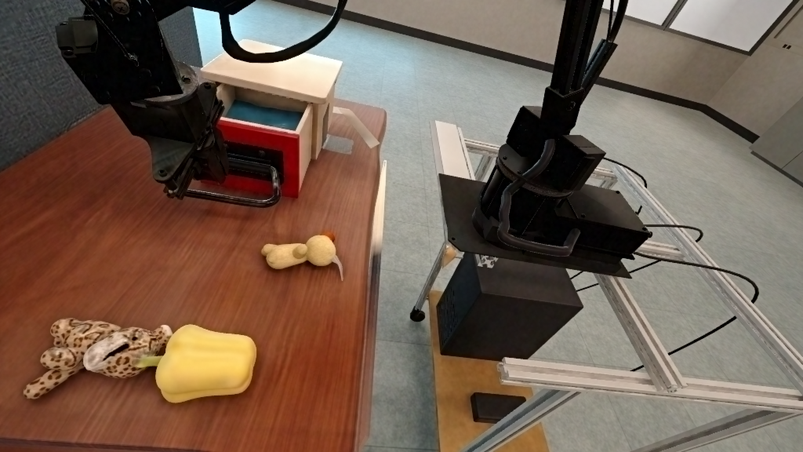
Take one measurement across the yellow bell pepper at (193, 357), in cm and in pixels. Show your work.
True size ≈ 5.0 cm
Opposite edges: (188, 324), (199, 397)
Size in the image = √((199 - 188)² + (397 - 324)²) = 74 px
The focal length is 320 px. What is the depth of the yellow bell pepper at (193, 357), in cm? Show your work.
Depth = focal length · true size / size in the image = 320 · 5.0 / 74 = 21.6 cm
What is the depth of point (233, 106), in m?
0.429
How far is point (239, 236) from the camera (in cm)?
35.0
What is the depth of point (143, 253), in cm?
31.0
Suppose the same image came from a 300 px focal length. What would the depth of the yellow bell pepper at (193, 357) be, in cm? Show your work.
Depth = focal length · true size / size in the image = 300 · 5.0 / 74 = 20.3 cm
